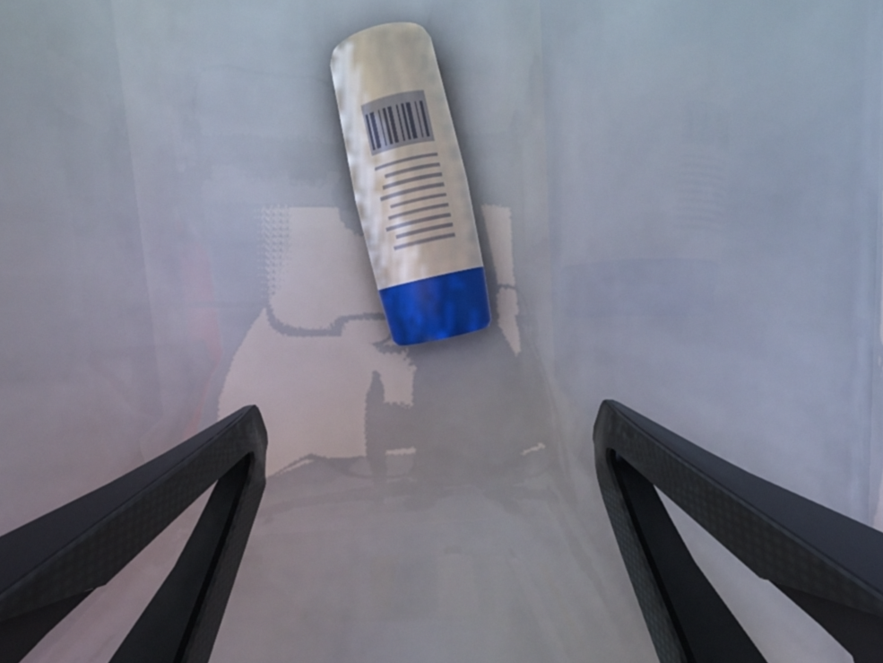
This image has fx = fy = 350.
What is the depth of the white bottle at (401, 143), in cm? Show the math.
Physical span ≈ 15.0 cm
Edge pixels: (376, 26), (443, 338)
Span in the image = √((443 - 376)² + (338 - 26)²) = 319 px
Distance = focal length × physical span / span in the image = 350 × 15.0 / 319 = 16.5 cm
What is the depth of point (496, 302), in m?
0.20
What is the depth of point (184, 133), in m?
0.18
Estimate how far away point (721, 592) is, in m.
0.12
